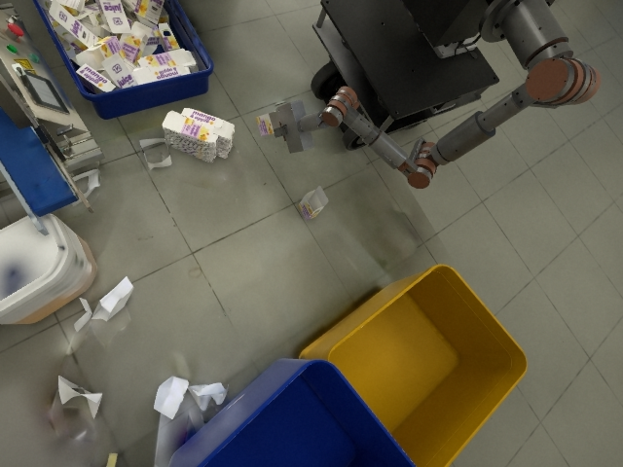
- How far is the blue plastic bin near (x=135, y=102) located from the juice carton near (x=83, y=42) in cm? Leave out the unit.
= 22
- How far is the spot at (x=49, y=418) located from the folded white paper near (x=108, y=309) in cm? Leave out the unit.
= 30
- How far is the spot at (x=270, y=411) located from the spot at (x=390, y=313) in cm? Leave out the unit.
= 52
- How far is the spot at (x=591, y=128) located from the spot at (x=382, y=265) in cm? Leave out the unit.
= 165
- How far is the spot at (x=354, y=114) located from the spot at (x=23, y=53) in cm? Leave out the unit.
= 99
